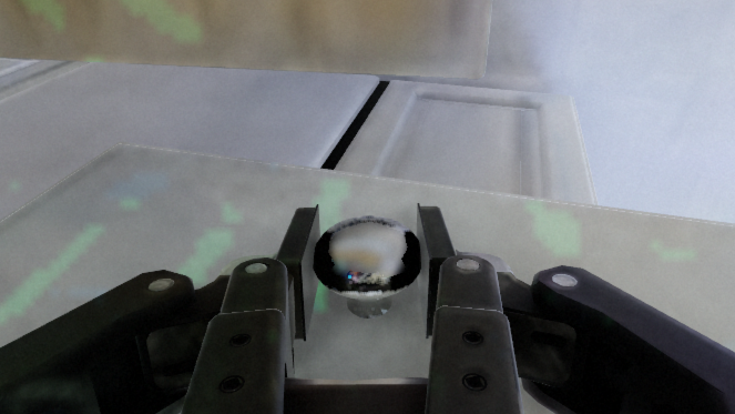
range offset pixel x=481, y=137 behind pixel x=131, y=235 (mm): 464
farther target (pixel x=233, y=139, pixel x=574, y=391): pixel x=233, y=139
direct distance pixel x=131, y=235–pixel x=574, y=391 (mm): 152
pixel x=324, y=403 camera depth (mm): 64
depth at pixel x=104, y=262 (mm): 156
depth of pixel x=100, y=301 (mm): 85
Distance (pixel x=104, y=262, pixel x=233, y=139) (mm): 470
